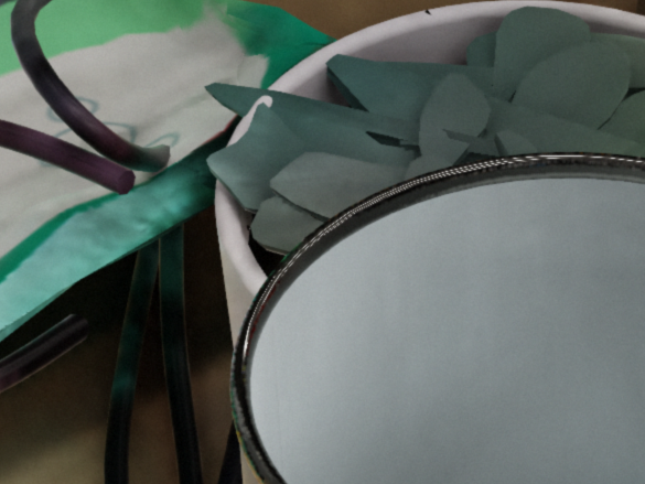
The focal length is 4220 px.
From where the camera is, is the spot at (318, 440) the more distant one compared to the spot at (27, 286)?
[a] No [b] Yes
a

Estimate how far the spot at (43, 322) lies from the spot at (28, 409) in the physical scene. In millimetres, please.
19 millimetres

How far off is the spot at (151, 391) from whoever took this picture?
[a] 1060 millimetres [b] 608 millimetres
b

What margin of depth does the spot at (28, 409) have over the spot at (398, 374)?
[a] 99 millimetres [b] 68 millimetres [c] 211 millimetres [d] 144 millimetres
a

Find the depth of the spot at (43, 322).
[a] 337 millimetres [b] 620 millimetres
b

